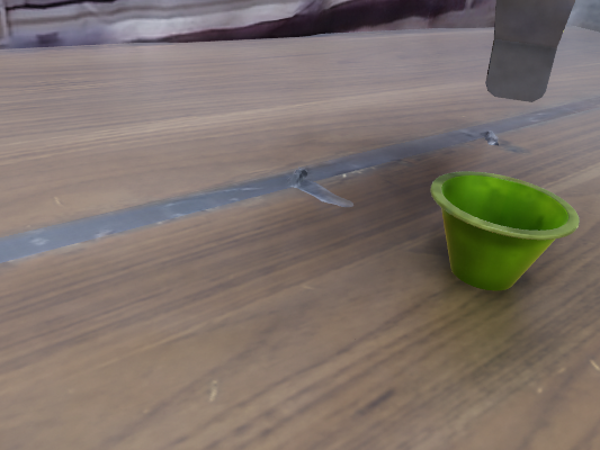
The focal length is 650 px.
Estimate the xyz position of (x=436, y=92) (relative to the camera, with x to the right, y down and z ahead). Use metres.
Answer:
(0.111, -0.108, 0.528)

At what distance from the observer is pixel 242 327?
216mm

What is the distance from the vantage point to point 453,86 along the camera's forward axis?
21.88 inches

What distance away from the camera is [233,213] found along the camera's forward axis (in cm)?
28.9

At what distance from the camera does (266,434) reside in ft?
0.57

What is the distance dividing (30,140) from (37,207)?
0.08 meters

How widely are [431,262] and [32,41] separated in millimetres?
371

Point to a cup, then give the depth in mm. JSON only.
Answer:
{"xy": [507, 217], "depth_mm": 275}

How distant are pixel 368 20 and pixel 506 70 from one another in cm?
58.7

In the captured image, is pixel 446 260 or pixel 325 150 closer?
pixel 446 260

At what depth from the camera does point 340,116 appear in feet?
1.44

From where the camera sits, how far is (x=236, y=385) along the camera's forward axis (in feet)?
0.62

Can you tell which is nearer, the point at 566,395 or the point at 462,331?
the point at 566,395

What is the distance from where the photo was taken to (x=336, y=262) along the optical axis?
26.2 centimetres

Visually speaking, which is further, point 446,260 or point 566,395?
point 446,260

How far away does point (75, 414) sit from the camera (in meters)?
0.17

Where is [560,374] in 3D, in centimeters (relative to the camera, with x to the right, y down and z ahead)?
(8.6, 5.0, 21.5)

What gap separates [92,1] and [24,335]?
382 millimetres
